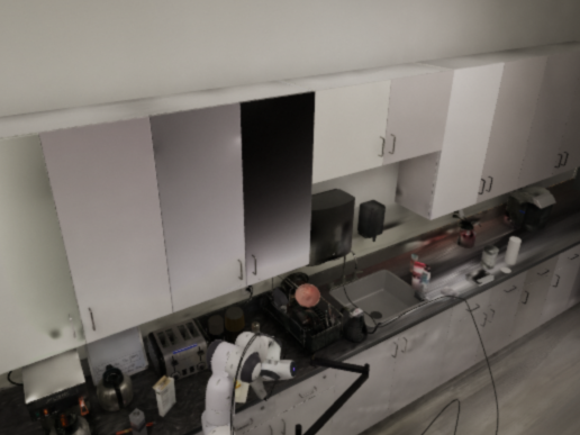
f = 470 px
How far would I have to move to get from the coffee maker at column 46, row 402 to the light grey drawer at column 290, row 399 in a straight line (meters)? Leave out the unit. 1.22
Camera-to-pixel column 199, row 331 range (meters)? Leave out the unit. 2.51
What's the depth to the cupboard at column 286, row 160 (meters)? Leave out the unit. 2.24
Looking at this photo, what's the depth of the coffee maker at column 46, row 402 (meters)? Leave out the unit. 1.81
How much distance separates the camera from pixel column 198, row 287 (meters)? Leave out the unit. 2.25
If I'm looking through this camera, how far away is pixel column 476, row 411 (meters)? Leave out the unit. 3.40
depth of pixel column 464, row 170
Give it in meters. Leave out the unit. 3.09
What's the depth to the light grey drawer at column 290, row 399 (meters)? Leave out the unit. 2.54
